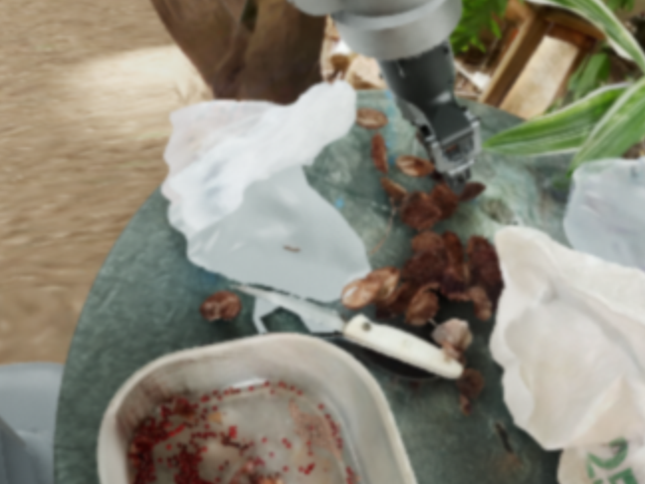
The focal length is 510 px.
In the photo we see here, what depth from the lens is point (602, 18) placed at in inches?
26.02

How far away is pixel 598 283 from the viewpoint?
468 millimetres

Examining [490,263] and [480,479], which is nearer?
[480,479]

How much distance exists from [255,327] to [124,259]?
139 mm

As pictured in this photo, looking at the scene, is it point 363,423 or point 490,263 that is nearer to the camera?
point 363,423

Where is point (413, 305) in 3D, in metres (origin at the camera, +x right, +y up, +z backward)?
(0.090, -0.063, -0.498)

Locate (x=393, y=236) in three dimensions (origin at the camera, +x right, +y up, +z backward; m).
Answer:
(0.076, 0.007, -0.545)

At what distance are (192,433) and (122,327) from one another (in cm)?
11.2

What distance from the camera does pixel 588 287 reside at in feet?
1.539

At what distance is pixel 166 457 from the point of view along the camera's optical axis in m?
0.370

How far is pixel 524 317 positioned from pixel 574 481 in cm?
17.8

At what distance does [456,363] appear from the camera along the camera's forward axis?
0.463 metres

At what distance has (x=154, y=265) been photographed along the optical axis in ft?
1.500

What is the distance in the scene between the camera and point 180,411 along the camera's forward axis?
38.5 cm

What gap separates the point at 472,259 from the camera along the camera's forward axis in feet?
1.713

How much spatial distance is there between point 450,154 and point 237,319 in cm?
23.4

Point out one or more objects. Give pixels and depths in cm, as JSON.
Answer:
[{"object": "white handled knife", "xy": [363, 329], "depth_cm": 45.9}, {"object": "potted plant", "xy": [636, 110], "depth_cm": 57.3}, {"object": "empty husk", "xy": [367, 285], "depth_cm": 49.1}, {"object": "plastic bag", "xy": [249, 146], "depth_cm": 46.9}]

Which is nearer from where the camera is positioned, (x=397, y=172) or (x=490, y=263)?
(x=490, y=263)
